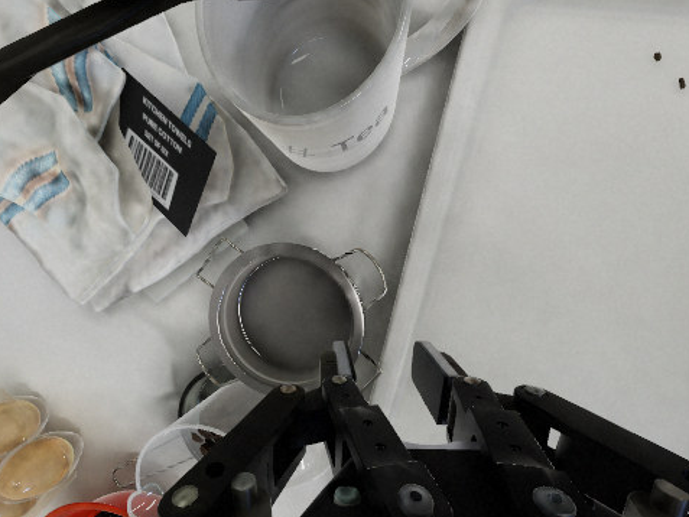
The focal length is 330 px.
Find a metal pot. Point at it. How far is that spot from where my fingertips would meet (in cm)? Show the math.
Where the fingertips would meet: at (381, 361), depth ≈ 16.5 cm
Metal pot: at (279, 311), depth ≈ 23.2 cm
Ahead = object depth − fingertip depth = 23.2 − 16.5 = 6.7 cm
Right of the fingertips ≈ -5.5 cm
Down from the fingertips ≈ -2.4 cm
Distance = √(ahead² + right² + down²) = √(6.7² + (-5.5)² + (-2.4)²) = 9.0 cm
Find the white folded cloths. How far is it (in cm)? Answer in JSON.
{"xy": [18, 161], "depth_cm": 19.6}
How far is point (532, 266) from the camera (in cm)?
20.1
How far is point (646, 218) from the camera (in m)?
0.185
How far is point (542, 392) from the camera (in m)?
0.110
